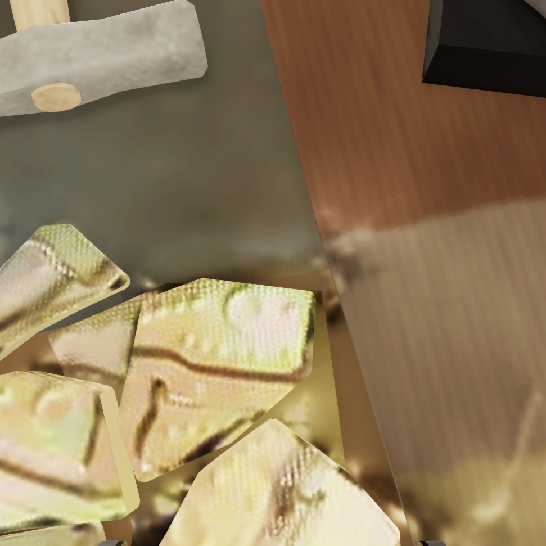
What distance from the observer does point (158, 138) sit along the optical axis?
7.74 inches

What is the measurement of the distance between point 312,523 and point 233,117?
148mm

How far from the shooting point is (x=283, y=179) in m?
0.192

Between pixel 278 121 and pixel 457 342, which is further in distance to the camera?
pixel 278 121

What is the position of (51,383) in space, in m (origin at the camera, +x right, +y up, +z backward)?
(-0.070, -0.035, -0.155)

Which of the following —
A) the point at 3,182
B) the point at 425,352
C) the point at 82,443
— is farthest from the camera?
the point at 3,182

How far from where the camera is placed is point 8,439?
0.505 feet

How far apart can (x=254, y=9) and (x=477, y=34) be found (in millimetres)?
89

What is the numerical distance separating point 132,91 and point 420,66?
0.113 m

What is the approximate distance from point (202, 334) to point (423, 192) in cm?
9.6

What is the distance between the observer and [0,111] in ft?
0.614

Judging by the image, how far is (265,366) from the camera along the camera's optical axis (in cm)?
16.1

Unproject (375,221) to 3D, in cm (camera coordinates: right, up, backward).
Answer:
(3.7, 1.8, -18.3)

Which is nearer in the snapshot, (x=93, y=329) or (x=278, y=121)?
(x=93, y=329)

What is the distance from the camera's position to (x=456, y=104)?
0.637 ft

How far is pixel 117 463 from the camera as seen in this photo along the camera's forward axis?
0.494 feet

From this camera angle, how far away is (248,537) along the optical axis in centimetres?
14.0
